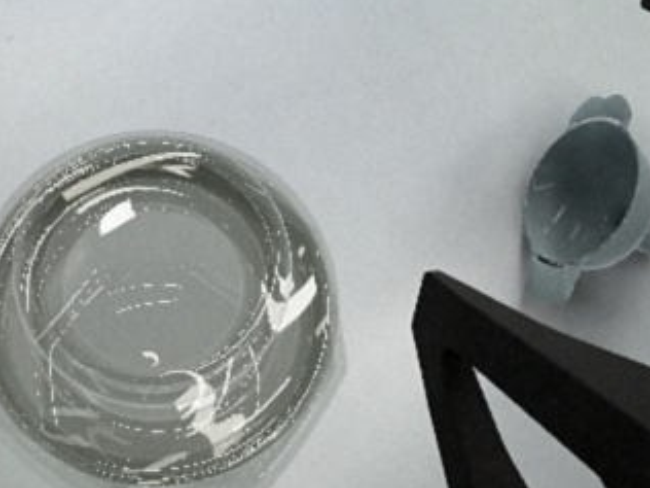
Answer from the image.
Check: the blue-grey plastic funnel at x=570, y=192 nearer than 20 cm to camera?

nope

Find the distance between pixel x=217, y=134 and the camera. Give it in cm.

34.4 cm

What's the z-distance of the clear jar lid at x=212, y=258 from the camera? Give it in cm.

13.9 cm

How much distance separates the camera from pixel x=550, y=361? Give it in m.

0.084 m

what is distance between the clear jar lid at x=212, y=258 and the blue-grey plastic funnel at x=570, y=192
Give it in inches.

11.4 in

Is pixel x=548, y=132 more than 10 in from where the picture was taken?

yep

